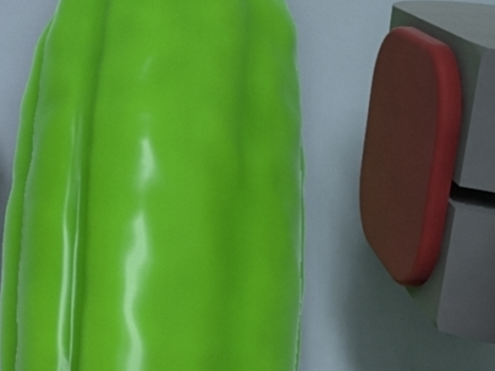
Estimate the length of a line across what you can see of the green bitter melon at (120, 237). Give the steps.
Real size ~ 4.8 cm
Edge pixels: (4, 230), (304, 249)
Size in pixels = sqrt((304 - 4)**2 + (249 - 230)**2) = 301 px
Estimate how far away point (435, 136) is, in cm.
10.8
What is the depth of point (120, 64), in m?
0.141
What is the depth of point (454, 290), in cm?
11.1
